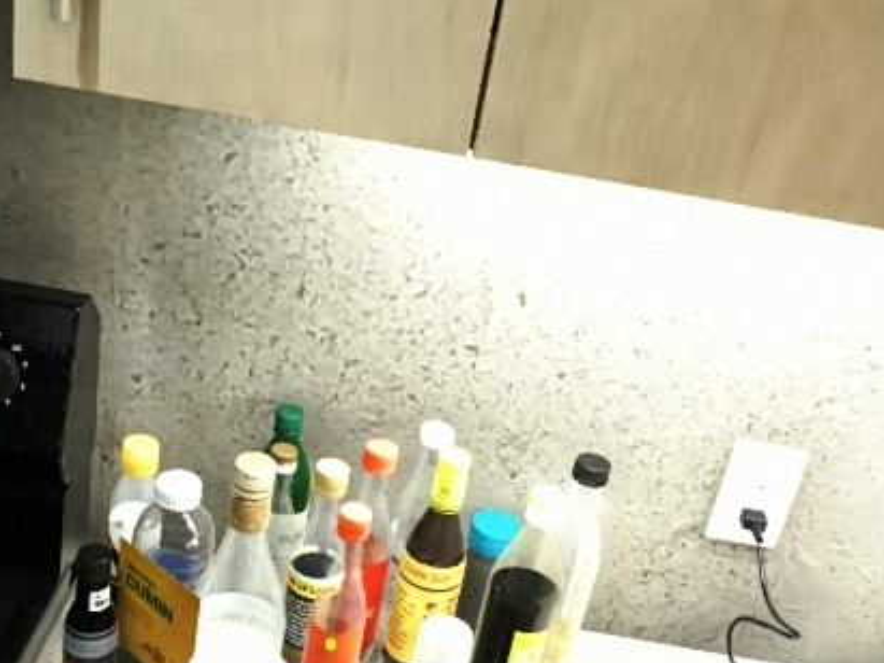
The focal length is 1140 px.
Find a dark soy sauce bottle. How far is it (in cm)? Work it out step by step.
Pixel: (512, 642)
Edge pixels: (484, 597), (556, 616)
Size in pixels = √((556 − 484)² + (616 − 597)²) = 74 px
Physical size ≈ 6.8 cm
Distance from the camera = focal length × physical size ÷ size in pixels = 1140 × 6.8 ÷ 74 = 104.8 cm
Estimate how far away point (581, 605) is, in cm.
111.9
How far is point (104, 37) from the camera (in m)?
0.724
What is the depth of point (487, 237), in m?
1.074
